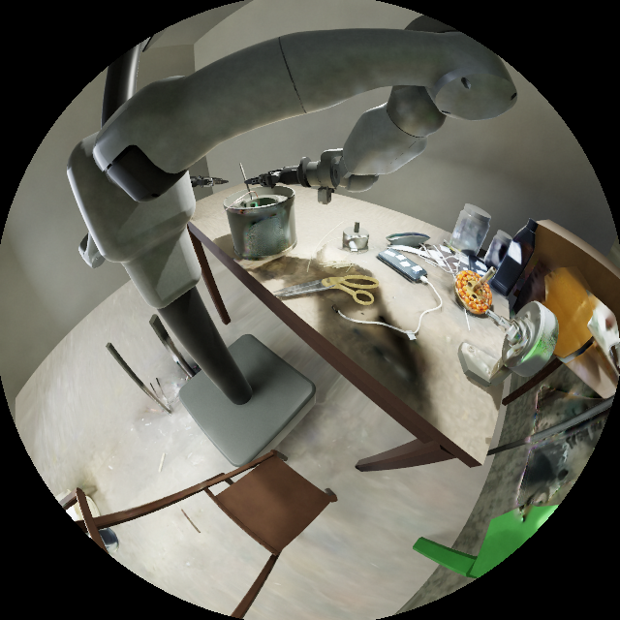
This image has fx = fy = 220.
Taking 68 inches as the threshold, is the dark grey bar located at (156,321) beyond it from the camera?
No.

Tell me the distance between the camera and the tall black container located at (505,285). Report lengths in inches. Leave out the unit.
18.5

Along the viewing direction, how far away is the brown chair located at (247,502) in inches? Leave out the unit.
22.8

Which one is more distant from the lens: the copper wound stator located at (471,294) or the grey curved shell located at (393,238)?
grey curved shell

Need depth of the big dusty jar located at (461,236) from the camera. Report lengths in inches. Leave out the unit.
23.2

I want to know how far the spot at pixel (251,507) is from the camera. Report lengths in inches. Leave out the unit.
22.3

